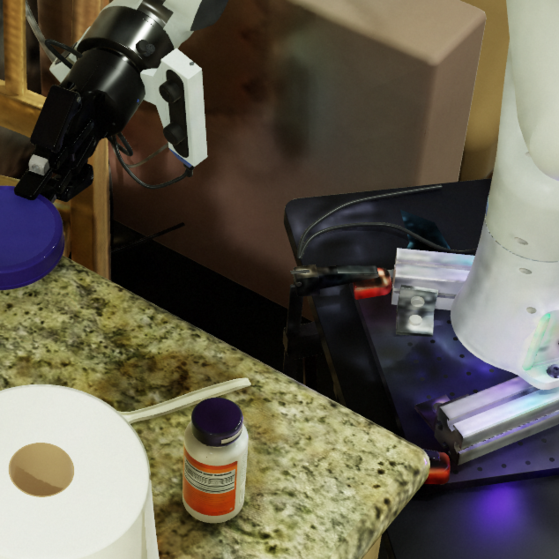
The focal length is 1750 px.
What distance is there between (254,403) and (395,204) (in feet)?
1.926

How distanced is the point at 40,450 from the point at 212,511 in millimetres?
317

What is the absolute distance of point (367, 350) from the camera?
1860 mm

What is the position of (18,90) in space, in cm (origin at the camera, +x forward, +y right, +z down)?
(214.9, -32.1, -23.3)

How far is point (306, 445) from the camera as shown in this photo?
57.65 inches

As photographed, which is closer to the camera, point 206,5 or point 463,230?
point 206,5

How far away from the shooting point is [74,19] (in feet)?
6.632

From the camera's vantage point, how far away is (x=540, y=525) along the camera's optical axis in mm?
1706

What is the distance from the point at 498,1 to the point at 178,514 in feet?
5.267

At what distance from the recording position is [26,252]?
156.2cm

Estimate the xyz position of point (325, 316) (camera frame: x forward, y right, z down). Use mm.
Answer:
(1892, 50, 41)

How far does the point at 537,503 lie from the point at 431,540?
0.388 ft

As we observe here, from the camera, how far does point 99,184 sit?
217.9 cm

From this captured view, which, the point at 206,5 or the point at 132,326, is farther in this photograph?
the point at 206,5

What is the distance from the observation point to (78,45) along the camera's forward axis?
1.712m

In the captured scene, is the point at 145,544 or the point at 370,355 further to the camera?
the point at 370,355

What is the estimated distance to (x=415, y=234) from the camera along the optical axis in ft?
6.494
